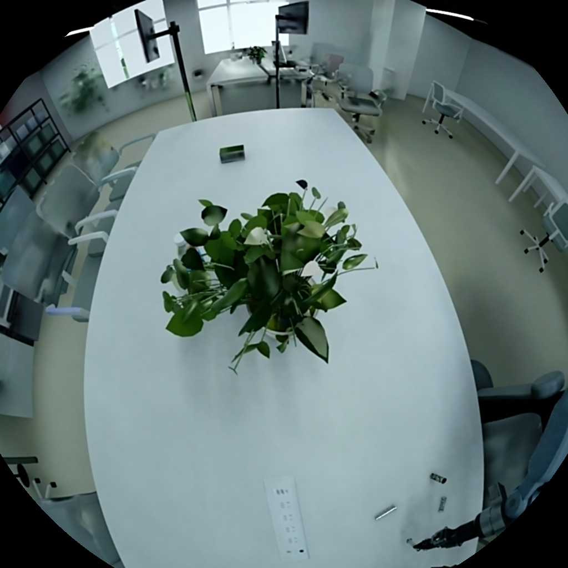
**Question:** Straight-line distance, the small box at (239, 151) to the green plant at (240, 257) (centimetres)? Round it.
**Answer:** 74 centimeters

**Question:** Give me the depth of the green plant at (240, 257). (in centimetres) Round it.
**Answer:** 31 centimeters

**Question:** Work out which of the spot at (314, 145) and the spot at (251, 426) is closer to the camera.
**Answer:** the spot at (251, 426)

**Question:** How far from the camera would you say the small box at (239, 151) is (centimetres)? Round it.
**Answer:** 83 centimeters

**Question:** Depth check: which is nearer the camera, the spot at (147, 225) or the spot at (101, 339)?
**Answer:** the spot at (101, 339)

